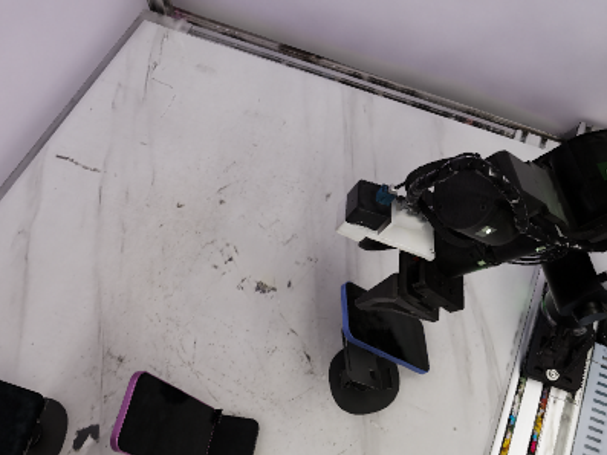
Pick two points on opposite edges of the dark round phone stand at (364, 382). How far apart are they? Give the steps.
True size: about 8.8 cm
Opposite edges: (330, 361), (392, 401)
Size in pixels = sqrt((392 - 330)^2 + (401 - 361)^2) = 74 px
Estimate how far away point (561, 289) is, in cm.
76.0
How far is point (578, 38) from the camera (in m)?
0.908
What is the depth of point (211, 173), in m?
0.970
